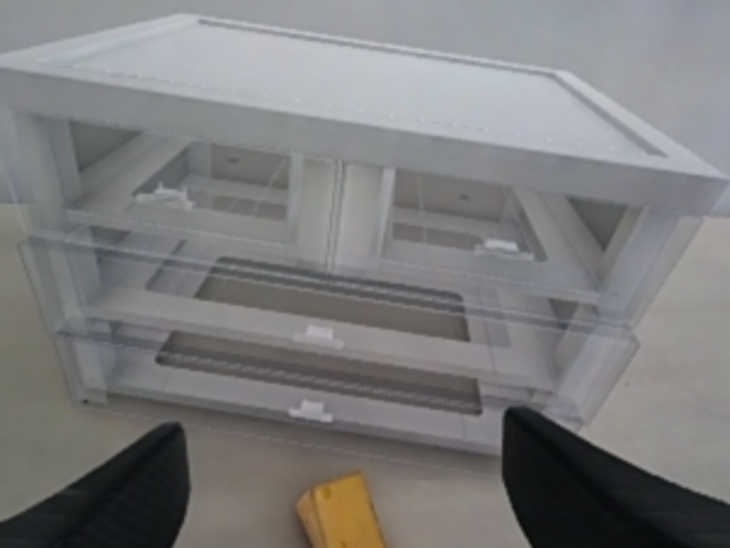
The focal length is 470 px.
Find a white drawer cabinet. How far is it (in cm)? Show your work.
Location: (316, 304)
Edge pixels: (9, 187), (657, 295)
Apparent size = sqrt((657 - 9)^2 + (295 - 187)^2) = 657 px
True size ≈ 35.5 cm
Depth = focal length * true size / apparent size = 470 * 35.5 / 657 = 25.4 cm
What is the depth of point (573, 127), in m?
0.263
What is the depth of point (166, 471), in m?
0.102
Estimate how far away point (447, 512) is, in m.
0.309
